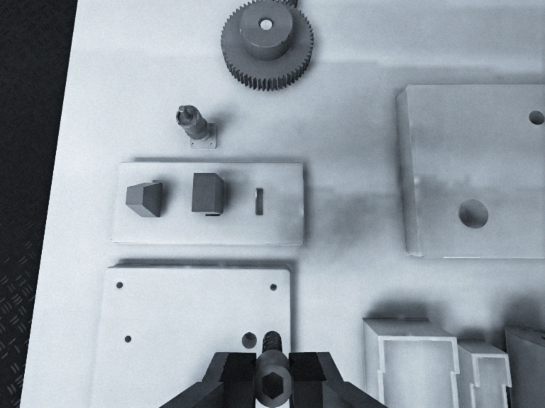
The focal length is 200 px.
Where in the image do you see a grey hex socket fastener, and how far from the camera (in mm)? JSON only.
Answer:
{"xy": [276, 365], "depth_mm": 65}

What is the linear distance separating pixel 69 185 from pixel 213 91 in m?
0.115

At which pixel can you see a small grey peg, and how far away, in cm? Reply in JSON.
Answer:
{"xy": [142, 197], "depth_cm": 10.8}

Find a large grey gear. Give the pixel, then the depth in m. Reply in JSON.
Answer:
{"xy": [245, 43], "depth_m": 0.128}

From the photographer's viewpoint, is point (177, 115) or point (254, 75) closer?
point (177, 115)

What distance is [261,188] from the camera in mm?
130

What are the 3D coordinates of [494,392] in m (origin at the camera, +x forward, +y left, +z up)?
(0.113, -0.123, -0.104)

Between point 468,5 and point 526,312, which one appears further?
point 468,5

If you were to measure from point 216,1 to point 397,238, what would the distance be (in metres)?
0.212

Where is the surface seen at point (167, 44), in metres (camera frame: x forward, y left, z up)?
(0.148, 0.076, 0.116)

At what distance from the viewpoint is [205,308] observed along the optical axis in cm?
11.8

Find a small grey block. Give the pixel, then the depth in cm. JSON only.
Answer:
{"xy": [203, 203], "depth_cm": 10.8}

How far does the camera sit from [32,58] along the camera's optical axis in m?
0.154

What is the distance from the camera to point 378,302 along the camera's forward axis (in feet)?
0.408

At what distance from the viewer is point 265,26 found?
5.00 inches

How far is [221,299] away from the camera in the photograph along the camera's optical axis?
0.388ft

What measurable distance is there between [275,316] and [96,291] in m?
0.112

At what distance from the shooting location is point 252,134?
0.139 metres

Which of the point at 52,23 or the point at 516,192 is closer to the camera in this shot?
the point at 516,192

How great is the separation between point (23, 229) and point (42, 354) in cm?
8.1

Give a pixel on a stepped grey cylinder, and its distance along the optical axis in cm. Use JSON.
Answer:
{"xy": [196, 129], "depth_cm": 11.6}

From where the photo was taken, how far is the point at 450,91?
126 mm
